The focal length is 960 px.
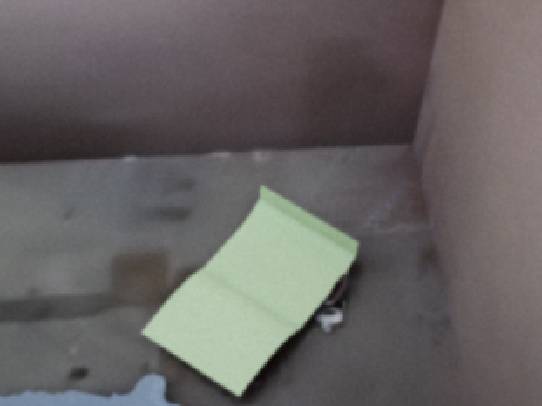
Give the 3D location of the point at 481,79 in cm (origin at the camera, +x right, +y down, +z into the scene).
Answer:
(18.9, -11.1, 85.1)

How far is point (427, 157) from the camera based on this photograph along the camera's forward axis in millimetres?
1077

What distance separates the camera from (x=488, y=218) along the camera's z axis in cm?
85.2

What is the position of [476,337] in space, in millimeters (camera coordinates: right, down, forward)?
(195, 128, 912)

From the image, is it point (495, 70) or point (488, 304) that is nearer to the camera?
point (495, 70)

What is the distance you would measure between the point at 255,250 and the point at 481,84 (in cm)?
32.4

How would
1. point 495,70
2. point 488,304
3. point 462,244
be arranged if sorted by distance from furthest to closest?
point 462,244, point 488,304, point 495,70

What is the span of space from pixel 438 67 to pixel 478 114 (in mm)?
154

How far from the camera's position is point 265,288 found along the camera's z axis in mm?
1017

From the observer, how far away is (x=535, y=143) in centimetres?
71.9

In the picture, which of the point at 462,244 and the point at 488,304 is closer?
the point at 488,304

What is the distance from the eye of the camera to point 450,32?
0.951 m

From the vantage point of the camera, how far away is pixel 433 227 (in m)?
1.068

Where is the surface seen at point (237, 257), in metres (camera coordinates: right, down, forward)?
(-0.035, 0.058, 1.043)

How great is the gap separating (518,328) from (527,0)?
0.871 feet

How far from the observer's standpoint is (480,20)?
847 millimetres

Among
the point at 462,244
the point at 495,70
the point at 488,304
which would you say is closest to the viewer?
the point at 495,70

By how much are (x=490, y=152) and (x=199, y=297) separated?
34.6cm

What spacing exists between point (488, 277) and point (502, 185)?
0.325 ft

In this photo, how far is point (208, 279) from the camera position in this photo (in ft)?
3.360

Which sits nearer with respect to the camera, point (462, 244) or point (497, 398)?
point (497, 398)

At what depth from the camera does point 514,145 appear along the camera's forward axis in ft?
2.522

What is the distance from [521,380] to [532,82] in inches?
9.64
